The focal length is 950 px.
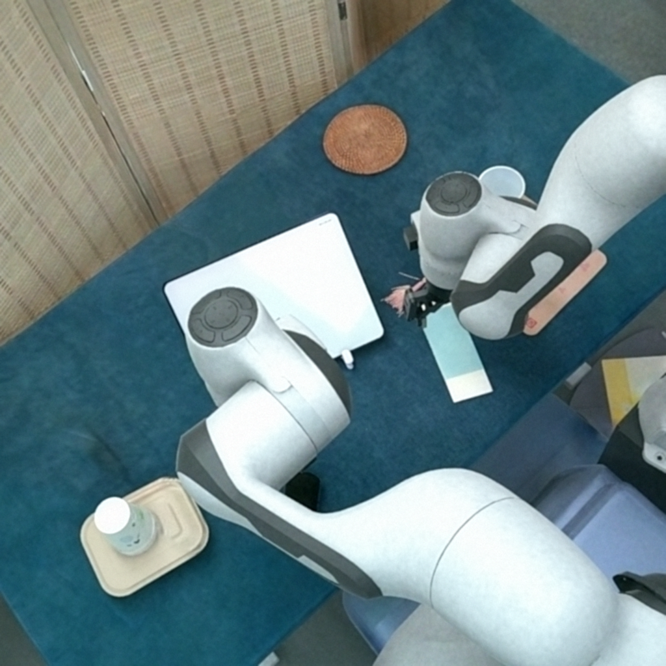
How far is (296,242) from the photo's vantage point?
1485 mm

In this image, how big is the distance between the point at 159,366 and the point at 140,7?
0.602 meters

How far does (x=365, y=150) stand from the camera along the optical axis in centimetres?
172.3

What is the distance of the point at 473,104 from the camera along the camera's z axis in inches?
68.97

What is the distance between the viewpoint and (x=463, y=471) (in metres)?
0.752

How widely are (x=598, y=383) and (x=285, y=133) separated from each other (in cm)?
102.2

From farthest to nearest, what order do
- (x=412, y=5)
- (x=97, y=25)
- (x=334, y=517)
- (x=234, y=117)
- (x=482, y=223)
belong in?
(x=412, y=5), (x=234, y=117), (x=97, y=25), (x=482, y=223), (x=334, y=517)

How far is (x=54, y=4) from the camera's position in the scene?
1.518 meters

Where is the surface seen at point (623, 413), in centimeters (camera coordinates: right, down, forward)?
(65.7, 18.2, 214.3)

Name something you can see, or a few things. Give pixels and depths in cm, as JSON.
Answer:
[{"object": "brown woven round coaster", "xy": [376, 138], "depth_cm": 173.3}]

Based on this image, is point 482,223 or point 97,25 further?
point 97,25

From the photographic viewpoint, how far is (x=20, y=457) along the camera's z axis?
153.6 cm

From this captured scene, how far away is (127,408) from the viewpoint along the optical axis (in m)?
1.555

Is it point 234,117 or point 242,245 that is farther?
point 234,117

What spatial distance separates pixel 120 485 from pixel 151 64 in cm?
75.1

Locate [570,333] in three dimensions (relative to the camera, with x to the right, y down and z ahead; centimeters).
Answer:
(38.6, 0.2, 153.7)

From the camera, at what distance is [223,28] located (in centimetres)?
167.9

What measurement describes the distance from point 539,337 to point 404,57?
63.3 cm
